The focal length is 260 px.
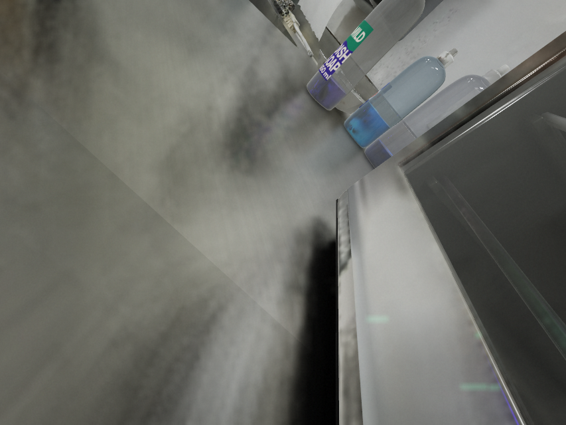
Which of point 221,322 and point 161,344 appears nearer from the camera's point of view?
point 161,344

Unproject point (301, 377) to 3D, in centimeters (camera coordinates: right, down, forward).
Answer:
(0.9, 8.0, 12.8)

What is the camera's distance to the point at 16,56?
0.112 meters

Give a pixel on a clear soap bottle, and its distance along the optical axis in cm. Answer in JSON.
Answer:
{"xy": [334, 81], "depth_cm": 52.7}

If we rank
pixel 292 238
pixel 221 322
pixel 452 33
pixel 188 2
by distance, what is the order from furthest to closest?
pixel 452 33
pixel 188 2
pixel 292 238
pixel 221 322

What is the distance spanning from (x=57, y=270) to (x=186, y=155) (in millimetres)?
96

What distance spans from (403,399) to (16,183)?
14.7 cm

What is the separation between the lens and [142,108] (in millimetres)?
154

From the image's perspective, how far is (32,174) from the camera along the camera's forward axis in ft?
0.297

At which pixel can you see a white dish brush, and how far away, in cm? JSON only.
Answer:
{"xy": [289, 20], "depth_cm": 103.9}

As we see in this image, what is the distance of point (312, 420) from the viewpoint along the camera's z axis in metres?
0.119

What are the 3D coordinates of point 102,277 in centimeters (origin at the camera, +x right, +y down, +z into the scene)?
(-6.4, 2.3, 8.9)

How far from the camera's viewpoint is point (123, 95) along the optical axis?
0.148 metres

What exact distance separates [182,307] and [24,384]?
0.158 ft

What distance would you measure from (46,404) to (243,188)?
140 millimetres

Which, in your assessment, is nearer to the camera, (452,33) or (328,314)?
(328,314)

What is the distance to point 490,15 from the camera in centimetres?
62.9

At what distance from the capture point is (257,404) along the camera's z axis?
10.4 centimetres

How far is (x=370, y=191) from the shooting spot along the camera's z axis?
0.638 feet

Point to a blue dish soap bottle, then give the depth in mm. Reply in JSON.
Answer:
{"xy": [365, 125], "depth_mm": 590}
